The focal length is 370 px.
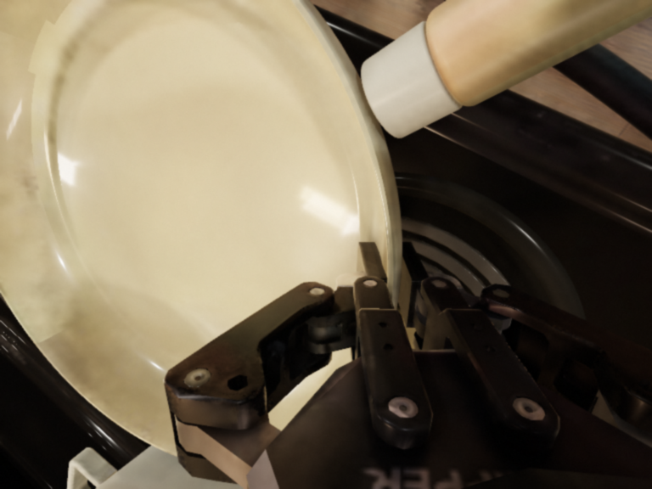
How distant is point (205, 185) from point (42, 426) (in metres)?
0.501

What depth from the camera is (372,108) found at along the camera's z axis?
0.380ft

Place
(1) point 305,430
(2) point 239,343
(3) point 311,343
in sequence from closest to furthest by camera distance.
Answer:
(1) point 305,430
(2) point 239,343
(3) point 311,343

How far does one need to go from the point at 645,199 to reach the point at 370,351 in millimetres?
165

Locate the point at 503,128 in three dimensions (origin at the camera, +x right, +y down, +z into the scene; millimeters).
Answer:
(89, -58, 185)

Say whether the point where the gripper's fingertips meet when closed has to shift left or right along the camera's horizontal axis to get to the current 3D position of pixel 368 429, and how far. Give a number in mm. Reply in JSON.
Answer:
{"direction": "left", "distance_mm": 18}

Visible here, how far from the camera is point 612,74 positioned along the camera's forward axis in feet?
0.707

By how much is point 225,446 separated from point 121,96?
0.215 meters

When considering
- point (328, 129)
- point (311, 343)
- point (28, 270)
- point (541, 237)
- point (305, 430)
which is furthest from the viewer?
point (28, 270)

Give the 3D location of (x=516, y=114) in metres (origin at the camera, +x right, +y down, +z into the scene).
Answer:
(0.093, -0.064, 0.181)

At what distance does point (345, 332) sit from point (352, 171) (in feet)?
0.270

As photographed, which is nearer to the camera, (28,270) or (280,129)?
(280,129)

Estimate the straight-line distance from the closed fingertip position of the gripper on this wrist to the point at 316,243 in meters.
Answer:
0.040

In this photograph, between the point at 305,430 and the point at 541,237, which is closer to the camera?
the point at 305,430

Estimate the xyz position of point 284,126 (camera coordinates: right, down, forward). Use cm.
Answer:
(-2.0, -5.8, 18.1)

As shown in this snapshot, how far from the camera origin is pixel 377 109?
0.115 meters

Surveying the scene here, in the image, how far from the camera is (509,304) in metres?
0.115

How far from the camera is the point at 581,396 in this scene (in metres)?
0.107

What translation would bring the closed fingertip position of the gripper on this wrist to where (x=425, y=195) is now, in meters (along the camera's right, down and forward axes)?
(0.032, -0.037, 0.045)

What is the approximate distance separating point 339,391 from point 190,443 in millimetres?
36

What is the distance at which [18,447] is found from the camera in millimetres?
466

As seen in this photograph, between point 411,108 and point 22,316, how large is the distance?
29.8 centimetres

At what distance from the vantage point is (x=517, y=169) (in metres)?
0.195

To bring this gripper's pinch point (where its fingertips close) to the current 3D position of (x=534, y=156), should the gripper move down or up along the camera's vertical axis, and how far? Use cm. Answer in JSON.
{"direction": "up", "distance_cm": 5.2}

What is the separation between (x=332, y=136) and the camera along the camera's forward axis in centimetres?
17.3

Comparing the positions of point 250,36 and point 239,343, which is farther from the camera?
point 250,36

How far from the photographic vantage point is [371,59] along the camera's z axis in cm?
11.7
